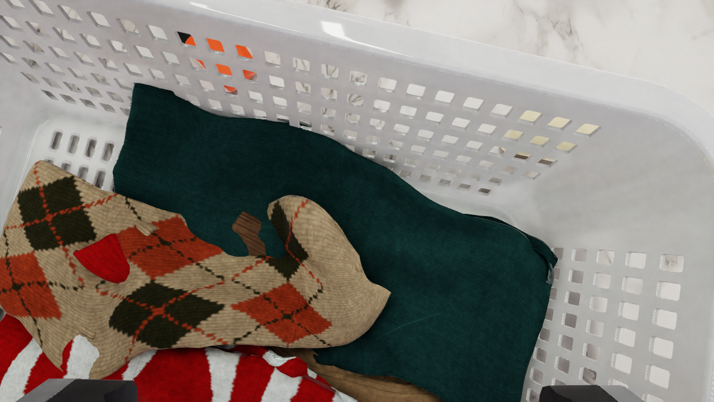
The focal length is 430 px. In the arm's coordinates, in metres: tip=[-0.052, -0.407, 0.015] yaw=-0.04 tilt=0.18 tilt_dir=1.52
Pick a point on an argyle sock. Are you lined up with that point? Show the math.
Argyle sock: pixel (326, 282)
Going straight down, the gripper lands at: (341, 318)
Offset right in the picture ≈ -0.008 m
Offset up in the picture ≈ 0.016 m
Picture right, in the arm's axes = (cos(yaw), sin(yaw)) = (cos(-0.04), sin(-0.04)) = (0.999, -0.040)
Picture up, in the arm's axes = (-sin(yaw), cos(yaw)) = (0.040, 0.999)
Move = offset right × picture right + offset up × picture up = -0.008 × (0.999, -0.040) + 0.016 × (0.040, 0.999) = (-0.007, 0.016) m
New position = tip + move = (-0.052, -0.407) + (-0.007, 0.016) = (-0.059, -0.391) m
Length of the move = √((-0.007)² + 0.016²) = 0.017 m
Lined up (within 0.02 m)? 0.017 < 0.02, so yes
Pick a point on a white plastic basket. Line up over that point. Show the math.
White plastic basket: pixel (650, 203)
Going straight down, the gripper lands at: (341, 318)
Offset right in the picture ≈ 0.114 m
Offset up in the picture ≈ 0.052 m
Picture right, in the arm's axes = (cos(yaw), sin(yaw)) = (cos(-0.04), sin(-0.04)) = (0.999, -0.040)
Picture up, in the arm's axes = (-sin(yaw), cos(yaw)) = (0.040, 0.999)
Move = offset right × picture right + offset up × picture up = 0.114 × (0.999, -0.040) + 0.052 × (0.040, 0.999) = (0.116, 0.047) m
New position = tip + move = (-0.052, -0.407) + (0.116, 0.047) = (0.064, -0.360) m
Length of the move = √(0.116² + 0.047²) = 0.125 m
Lined up before the move (within 0.02 m)? 0.125 ≥ 0.02, so no
